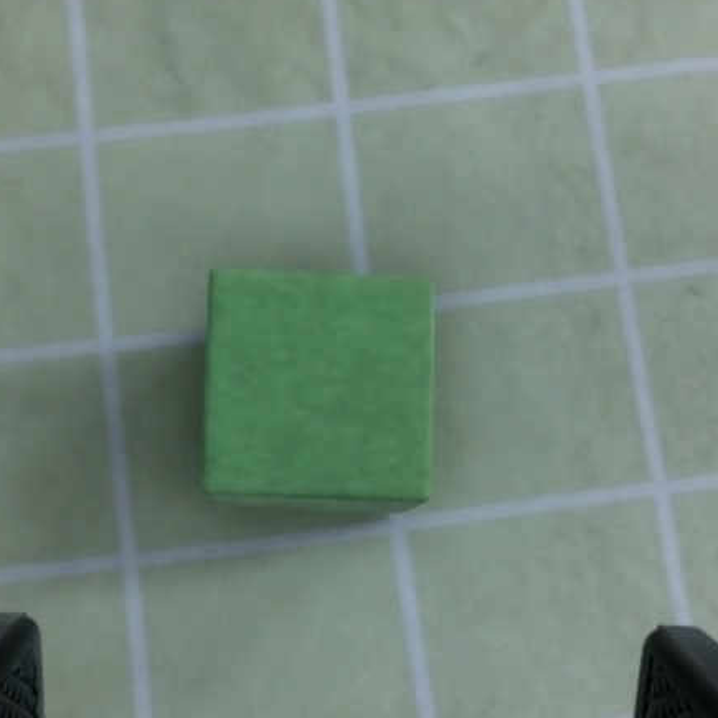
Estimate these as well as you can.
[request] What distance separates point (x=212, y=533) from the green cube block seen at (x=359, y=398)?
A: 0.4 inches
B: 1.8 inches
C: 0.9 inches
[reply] B
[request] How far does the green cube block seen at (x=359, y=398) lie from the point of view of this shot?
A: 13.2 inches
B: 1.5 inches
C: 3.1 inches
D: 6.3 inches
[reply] D
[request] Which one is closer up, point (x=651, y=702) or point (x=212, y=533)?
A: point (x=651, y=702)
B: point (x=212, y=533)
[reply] A
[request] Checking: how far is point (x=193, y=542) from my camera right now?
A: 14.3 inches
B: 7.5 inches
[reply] B
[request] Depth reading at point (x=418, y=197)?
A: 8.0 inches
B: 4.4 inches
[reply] A
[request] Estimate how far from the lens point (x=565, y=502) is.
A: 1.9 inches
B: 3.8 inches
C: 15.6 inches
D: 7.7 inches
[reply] D
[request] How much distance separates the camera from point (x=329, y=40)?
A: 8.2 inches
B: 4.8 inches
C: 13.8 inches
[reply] A
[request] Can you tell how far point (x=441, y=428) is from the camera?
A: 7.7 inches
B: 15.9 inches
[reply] A
